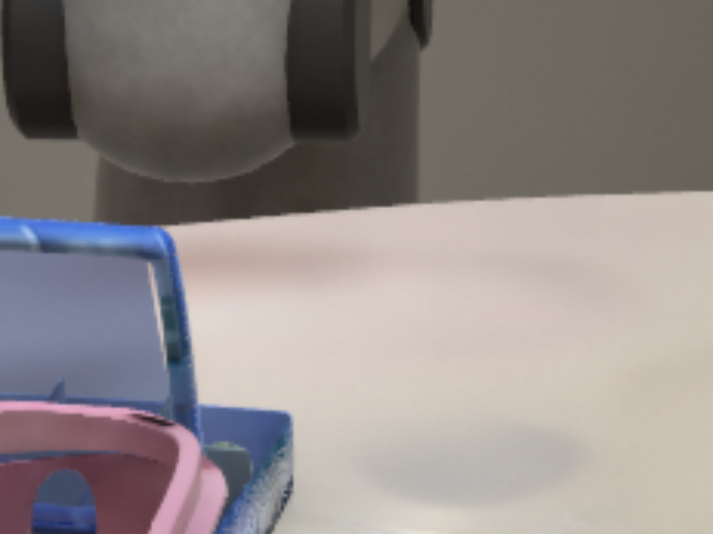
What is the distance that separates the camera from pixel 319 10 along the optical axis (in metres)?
1.759

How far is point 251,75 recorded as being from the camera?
5.765ft

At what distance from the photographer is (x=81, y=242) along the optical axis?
124.9cm

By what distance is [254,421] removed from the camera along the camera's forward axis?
56.31 inches

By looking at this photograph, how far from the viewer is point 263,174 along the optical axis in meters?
2.033

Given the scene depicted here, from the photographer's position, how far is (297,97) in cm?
177.2
